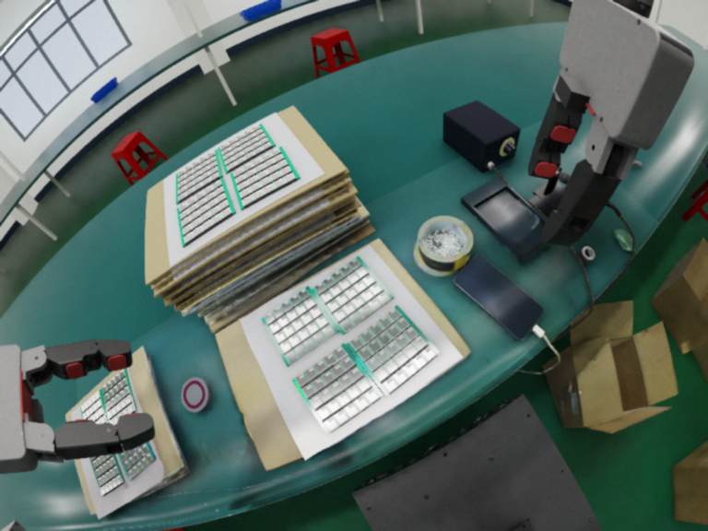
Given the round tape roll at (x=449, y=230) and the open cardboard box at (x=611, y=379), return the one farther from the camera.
the open cardboard box
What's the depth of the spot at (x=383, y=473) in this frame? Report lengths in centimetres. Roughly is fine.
75 centimetres
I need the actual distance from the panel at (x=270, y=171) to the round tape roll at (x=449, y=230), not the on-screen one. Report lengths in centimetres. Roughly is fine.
33 centimetres
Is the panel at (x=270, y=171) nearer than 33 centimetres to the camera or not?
no
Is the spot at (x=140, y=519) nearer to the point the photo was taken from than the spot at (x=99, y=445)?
no
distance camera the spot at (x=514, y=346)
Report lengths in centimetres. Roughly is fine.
42 centimetres
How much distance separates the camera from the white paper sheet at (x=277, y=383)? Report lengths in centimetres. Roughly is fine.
46 centimetres
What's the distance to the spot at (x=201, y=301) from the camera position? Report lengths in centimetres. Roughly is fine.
50 centimetres
